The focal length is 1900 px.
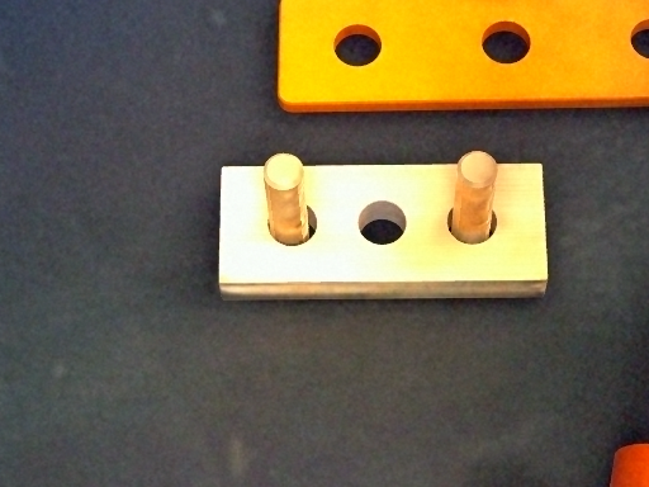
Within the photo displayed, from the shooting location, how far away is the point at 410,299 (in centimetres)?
44.1

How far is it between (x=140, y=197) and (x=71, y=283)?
0.03 m

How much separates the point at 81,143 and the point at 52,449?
0.252 ft

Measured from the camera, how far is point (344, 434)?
42.8 centimetres

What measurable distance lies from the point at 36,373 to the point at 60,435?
0.053 ft

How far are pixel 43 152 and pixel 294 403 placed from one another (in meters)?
0.09

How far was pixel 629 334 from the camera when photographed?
1.431 ft

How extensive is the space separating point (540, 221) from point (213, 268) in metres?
0.08

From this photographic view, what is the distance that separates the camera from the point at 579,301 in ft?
1.44

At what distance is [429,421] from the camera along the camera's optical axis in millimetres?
429

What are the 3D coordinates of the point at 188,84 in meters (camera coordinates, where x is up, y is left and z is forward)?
(0.039, 0.033, 0.464)

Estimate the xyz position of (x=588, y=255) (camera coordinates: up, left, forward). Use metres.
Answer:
(-0.003, -0.062, 0.444)

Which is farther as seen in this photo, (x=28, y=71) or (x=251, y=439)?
(x=28, y=71)

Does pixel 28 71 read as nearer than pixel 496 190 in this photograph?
No

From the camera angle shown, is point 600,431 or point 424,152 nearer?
point 600,431

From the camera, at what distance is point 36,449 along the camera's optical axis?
1.407ft

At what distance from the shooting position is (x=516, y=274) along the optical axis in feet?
1.41

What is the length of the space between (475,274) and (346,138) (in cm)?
5.1

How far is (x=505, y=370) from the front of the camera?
0.43 meters

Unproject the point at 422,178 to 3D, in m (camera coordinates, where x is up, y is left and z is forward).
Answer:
(0.015, -0.023, 0.440)

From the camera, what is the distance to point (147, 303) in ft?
1.45
